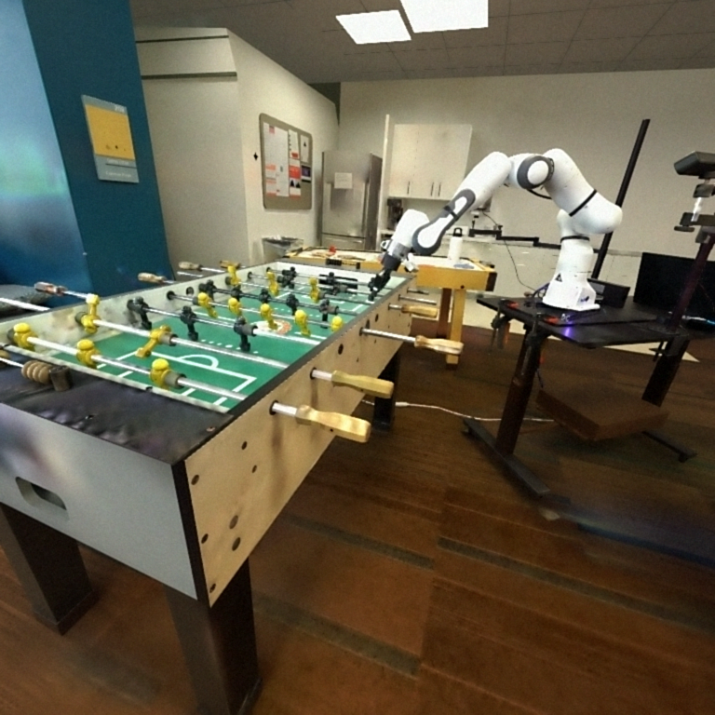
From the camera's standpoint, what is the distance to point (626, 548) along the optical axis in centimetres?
134.5

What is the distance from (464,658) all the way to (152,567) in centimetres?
91.4

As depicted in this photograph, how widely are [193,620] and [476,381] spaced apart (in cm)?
230.2

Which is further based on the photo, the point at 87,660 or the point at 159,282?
the point at 159,282

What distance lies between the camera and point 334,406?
0.91m

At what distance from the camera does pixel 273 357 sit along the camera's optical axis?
0.98 meters

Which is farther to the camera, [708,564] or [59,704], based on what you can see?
[708,564]

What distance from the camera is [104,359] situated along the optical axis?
720mm

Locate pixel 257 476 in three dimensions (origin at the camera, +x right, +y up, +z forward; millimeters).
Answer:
(-174, -206, 603)

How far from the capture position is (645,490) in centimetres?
164.4

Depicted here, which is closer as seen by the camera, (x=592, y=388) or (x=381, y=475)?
(x=381, y=475)

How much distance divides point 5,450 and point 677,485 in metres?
2.46

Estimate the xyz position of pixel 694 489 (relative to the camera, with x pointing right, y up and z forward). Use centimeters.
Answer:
(162.1, -63.3, 167.0)

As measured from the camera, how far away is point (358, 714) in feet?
2.83

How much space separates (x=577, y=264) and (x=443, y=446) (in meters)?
1.05

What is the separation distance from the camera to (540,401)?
1.88 meters

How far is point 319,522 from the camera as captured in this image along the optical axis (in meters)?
1.37
